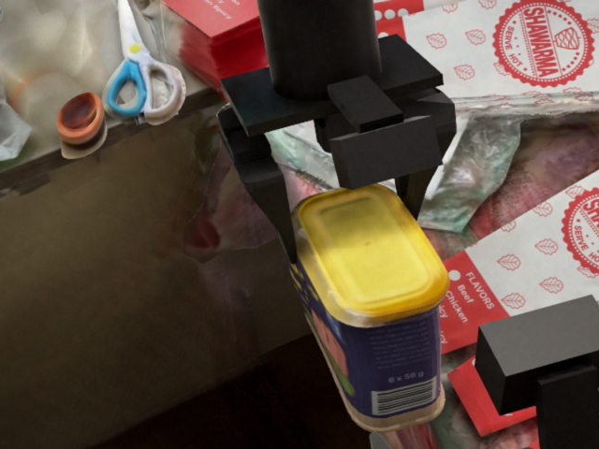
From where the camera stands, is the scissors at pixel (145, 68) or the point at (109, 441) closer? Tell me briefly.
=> The scissors at pixel (145, 68) is closer.
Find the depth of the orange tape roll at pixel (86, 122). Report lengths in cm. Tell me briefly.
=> Close to 76.2 centimeters.
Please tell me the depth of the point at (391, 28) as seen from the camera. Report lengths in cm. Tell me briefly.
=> I'd say 75.3 centimeters.
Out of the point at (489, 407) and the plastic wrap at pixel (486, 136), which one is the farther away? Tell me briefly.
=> I think the plastic wrap at pixel (486, 136).
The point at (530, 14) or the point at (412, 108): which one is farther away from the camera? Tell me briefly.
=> It's the point at (530, 14).
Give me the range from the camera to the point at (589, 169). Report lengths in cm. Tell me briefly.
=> Somewhere near 73.6 centimeters.
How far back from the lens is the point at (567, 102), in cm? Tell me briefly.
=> That's 73.1 centimeters.
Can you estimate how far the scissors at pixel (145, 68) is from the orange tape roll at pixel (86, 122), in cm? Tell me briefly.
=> It comes to 6.9 centimeters.
